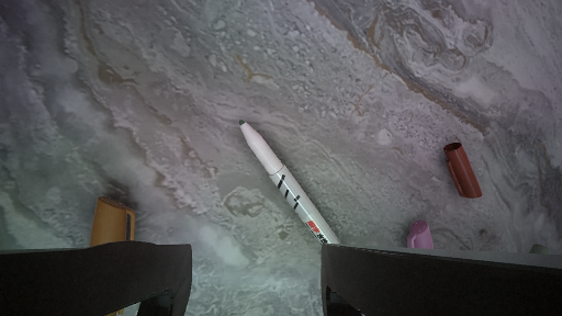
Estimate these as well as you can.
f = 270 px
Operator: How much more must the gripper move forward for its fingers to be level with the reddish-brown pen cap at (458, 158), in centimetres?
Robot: 10.4
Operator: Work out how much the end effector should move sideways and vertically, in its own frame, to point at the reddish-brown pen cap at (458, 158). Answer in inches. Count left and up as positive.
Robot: (-4.7, 0.8)
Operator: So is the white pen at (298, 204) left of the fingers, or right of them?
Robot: right
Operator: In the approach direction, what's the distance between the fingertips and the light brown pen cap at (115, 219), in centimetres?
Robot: 4.3
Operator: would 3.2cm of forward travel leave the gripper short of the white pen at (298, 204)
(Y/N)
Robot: Y
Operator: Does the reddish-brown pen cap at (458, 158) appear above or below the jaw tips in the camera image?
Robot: above
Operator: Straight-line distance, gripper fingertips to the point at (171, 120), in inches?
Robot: 3.4
